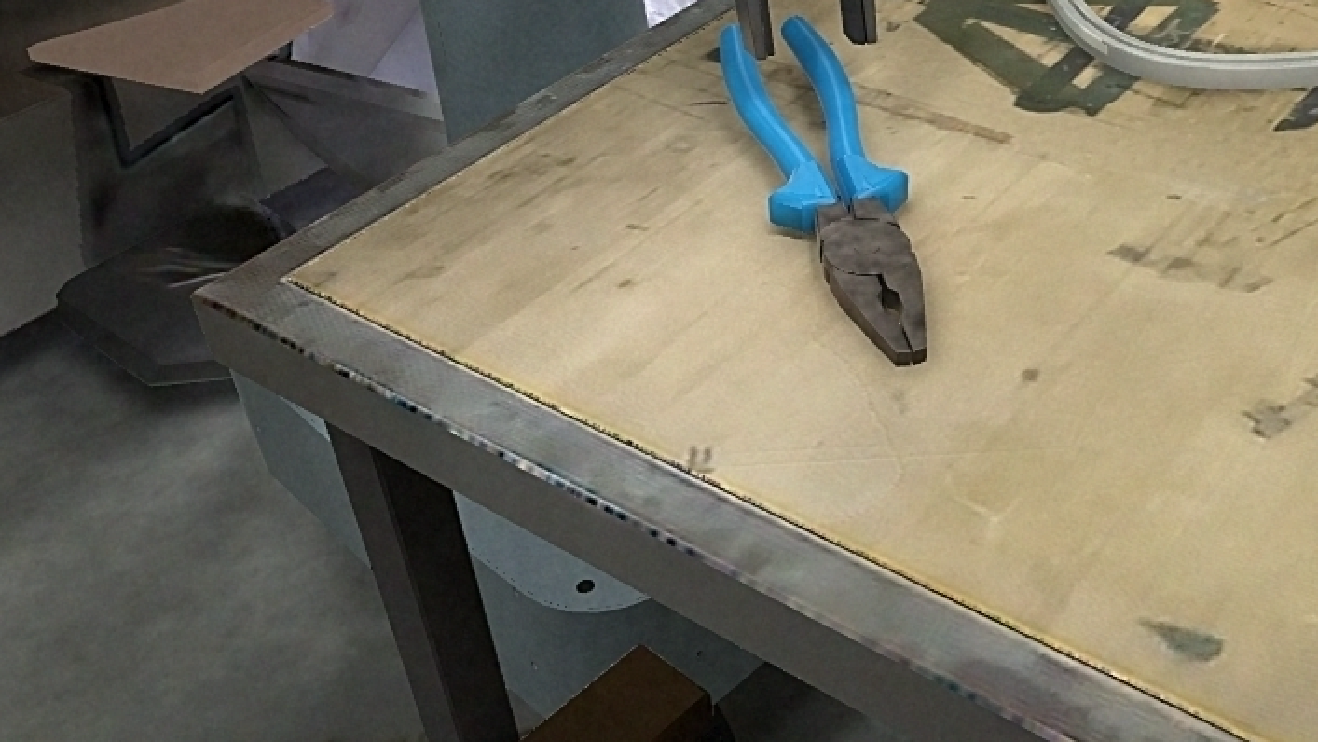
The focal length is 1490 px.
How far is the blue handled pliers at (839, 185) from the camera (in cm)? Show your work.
Real size ≈ 4.3 cm
Edge pixels: (775, 224), (876, 164)
Apparent size = sqrt((876 - 775)^2 + (224 - 164)^2) = 117 px
Depth = focal length * real size / apparent size = 1490 * 4.3 / 117 = 54.8 cm
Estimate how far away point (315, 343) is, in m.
0.503
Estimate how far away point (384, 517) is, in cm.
59.2
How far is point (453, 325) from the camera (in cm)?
50.6
